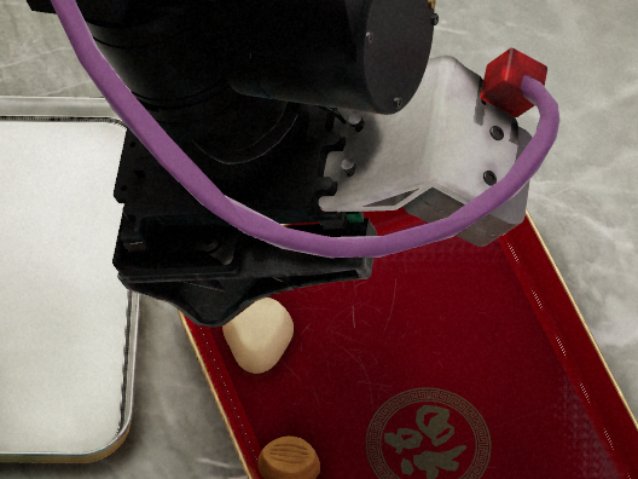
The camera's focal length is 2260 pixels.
Euclidean distance the small caramel-brown sweet @ (278, 456) to point (613, 284) (cm)	18.2
distance camera to point (237, 212) (cm)	70.3
point (237, 212) to point (410, 381) straight line (cm)	32.4
camera-to-point (410, 381) distance (cm)	101.3
depth at the small caramel-brown sweet @ (278, 456) (cm)	97.7
point (29, 109) to point (74, 398) dist (cm)	15.4
point (29, 109) z distance from camera (cm)	108.2
dist point (598, 133) to point (451, 375) (cm)	15.1
